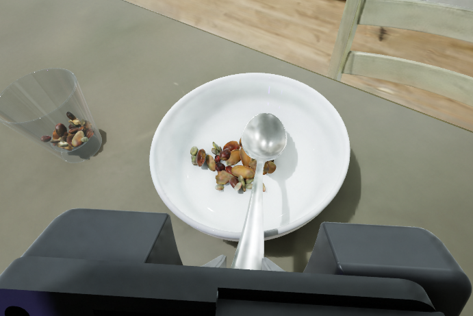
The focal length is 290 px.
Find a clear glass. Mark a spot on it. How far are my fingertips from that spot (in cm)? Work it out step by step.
Where the fingertips would meet: pixel (241, 263), depth ≈ 15.4 cm
Clear glass: pixel (53, 126), depth ≈ 26.9 cm
Ahead = object depth − fingertip depth = 26.9 − 15.4 = 11.5 cm
Right of the fingertips ≈ -17.3 cm
Down from the fingertips ≈ -7.3 cm
Total distance = √(ahead² + right² + down²) = √(11.5² + (-17.3)² + (-7.3)²) = 22.0 cm
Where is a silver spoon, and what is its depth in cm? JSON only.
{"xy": [267, 135], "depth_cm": 26.8}
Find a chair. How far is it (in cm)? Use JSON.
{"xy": [406, 72], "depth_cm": 52.8}
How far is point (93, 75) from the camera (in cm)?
42.9
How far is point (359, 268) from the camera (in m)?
0.043
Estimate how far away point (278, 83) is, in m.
0.289
